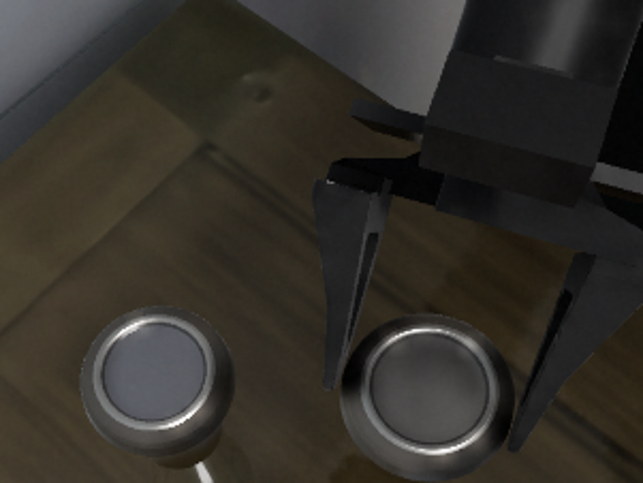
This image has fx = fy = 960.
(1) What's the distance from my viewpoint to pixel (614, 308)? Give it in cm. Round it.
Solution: 31 centimetres.
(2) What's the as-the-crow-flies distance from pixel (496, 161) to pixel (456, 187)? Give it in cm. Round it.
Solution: 6 centimetres.
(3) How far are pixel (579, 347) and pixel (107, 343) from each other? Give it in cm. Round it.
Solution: 18 centimetres.
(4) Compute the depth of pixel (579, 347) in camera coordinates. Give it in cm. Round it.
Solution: 32 centimetres.
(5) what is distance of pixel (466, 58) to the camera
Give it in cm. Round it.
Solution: 25 centimetres.
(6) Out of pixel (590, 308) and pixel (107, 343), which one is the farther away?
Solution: Pixel (107, 343).
